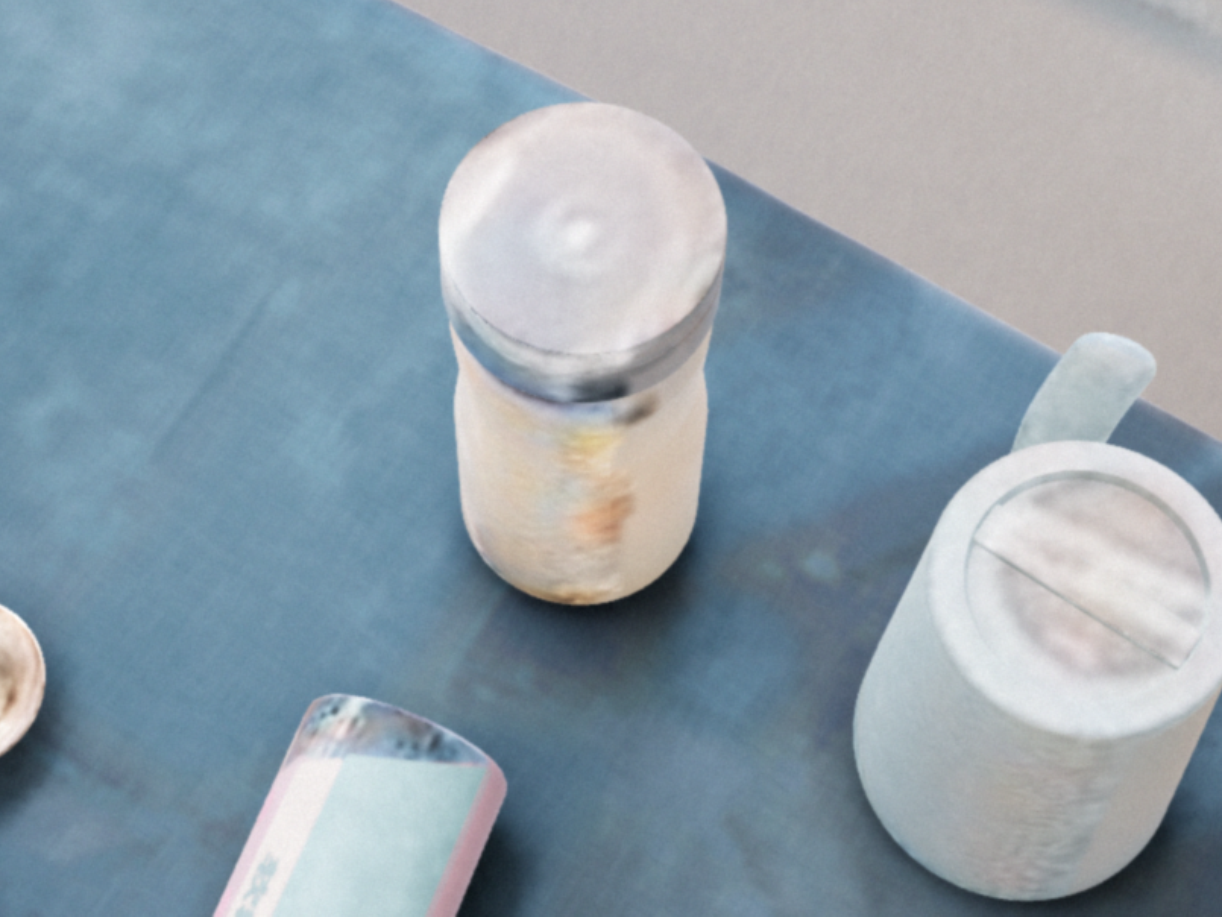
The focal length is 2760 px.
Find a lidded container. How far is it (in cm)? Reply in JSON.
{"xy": [973, 746], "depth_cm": 57.9}
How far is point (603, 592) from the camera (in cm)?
66.6
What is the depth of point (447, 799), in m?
0.610
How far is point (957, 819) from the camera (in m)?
0.614
